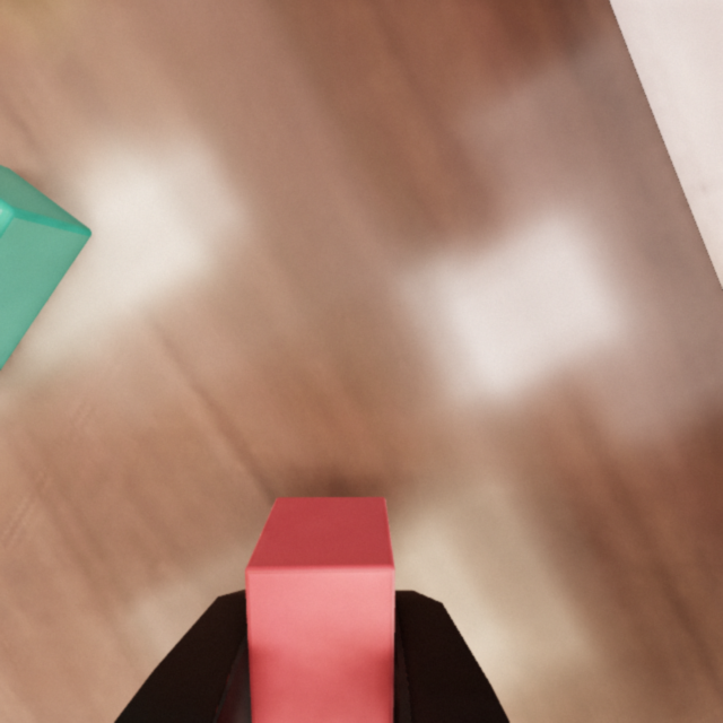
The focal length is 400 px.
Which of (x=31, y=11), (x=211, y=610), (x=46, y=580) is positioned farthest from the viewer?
(x=46, y=580)

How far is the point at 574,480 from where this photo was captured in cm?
13.0

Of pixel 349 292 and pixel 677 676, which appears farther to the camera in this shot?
pixel 677 676

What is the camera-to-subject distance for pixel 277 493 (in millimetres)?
129

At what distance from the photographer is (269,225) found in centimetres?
11.7

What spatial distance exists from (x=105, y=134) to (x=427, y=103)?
0.092 m

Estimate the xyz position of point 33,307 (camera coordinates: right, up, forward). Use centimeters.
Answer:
(-9.4, 1.5, 11.4)

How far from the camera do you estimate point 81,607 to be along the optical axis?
13.3 cm

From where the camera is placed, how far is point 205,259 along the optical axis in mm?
118

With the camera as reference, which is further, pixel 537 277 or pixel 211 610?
pixel 537 277

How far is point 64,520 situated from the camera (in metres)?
0.129

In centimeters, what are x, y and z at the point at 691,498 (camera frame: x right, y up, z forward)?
(10.9, -4.5, 13.2)

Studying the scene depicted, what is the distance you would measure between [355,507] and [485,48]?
12.9 centimetres

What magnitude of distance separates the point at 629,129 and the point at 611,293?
47 mm

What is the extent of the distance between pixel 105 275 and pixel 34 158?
0.120 feet

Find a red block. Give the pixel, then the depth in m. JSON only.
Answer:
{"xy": [322, 589], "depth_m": 0.076}

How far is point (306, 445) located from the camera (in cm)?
12.6

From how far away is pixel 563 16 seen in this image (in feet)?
0.361
